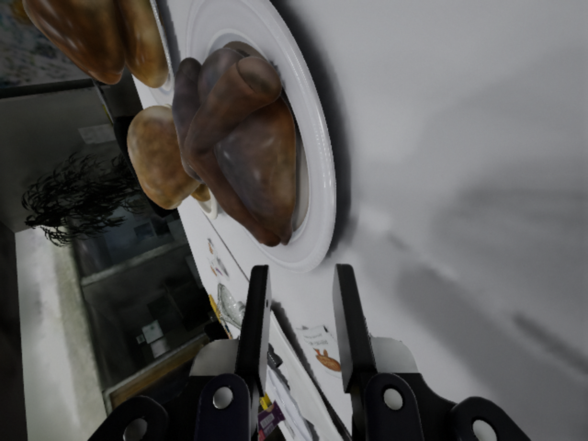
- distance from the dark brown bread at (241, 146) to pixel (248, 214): 4.8 cm
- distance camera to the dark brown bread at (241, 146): 14.3 cm
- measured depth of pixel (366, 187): 11.6 cm
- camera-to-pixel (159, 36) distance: 24.6 cm
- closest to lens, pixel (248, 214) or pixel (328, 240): pixel (328, 240)
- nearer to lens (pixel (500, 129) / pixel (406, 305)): pixel (500, 129)
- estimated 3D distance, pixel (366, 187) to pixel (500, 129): 5.3 cm
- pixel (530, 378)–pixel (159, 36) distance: 34.9 cm
